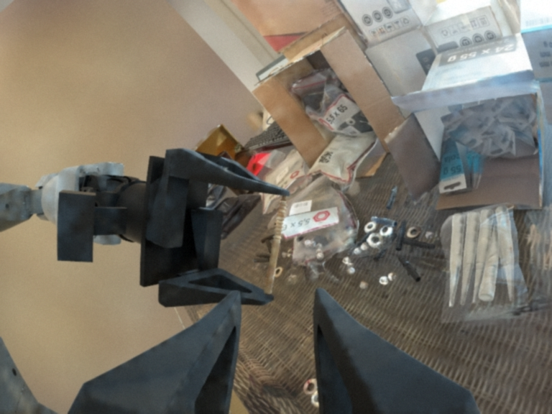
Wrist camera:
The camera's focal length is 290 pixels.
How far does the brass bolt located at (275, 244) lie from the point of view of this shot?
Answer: Depth: 182mm.
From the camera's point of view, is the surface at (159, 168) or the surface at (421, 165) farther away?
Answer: The surface at (421, 165), it's more distant.
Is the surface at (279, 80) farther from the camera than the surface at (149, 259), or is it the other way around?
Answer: The farther one is the surface at (279, 80).
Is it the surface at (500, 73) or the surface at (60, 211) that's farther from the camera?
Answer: the surface at (500, 73)
